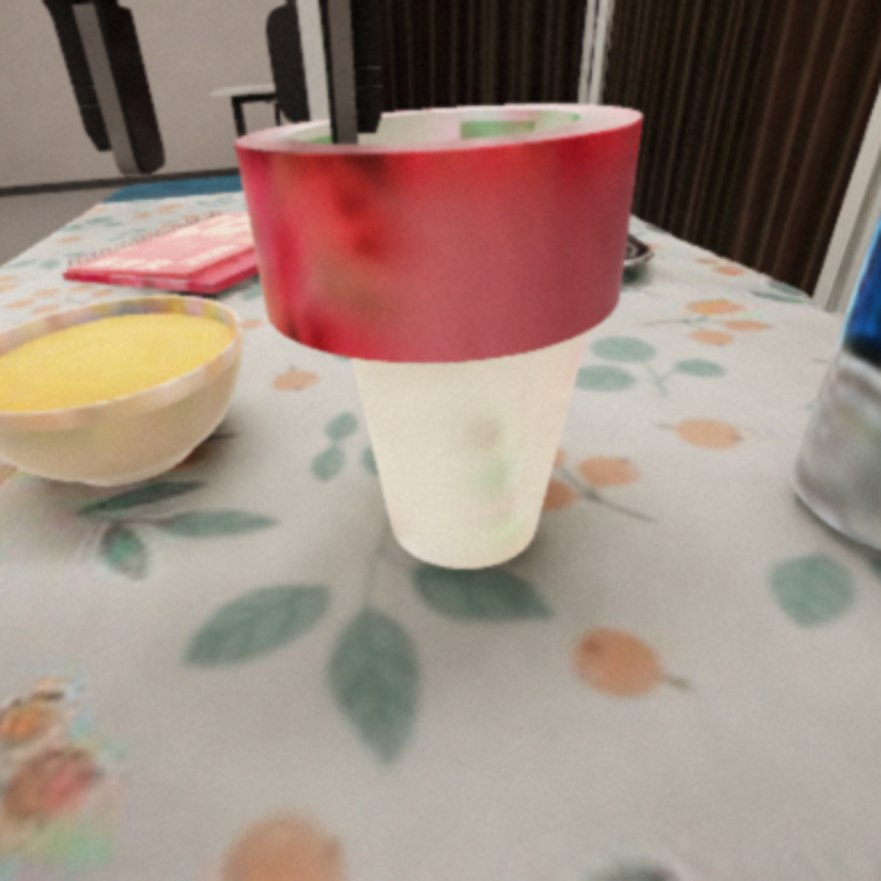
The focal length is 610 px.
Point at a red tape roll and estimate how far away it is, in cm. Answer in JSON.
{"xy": [478, 219], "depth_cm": 12.8}
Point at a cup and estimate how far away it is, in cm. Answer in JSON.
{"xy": [455, 462], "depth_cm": 17.3}
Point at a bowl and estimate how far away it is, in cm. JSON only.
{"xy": [161, 420], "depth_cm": 22.3}
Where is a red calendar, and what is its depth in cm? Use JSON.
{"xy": [219, 251], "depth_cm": 51.2}
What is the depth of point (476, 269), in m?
0.133
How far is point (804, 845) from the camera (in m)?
0.128
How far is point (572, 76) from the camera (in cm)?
87.3
